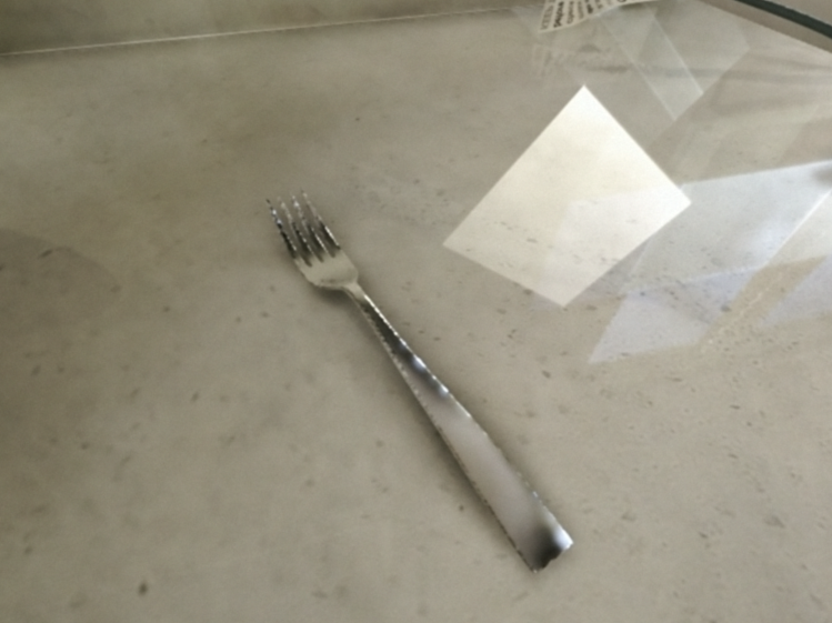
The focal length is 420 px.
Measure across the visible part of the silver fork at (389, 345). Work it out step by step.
Actual size: about 19.0 cm
Opposite edges: (278, 201), (554, 559)
Size in the image = sqrt((554 - 278)^2 + (559 - 201)^2) = 452 px
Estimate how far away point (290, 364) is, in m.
0.169
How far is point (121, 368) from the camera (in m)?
0.170
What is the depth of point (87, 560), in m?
0.126
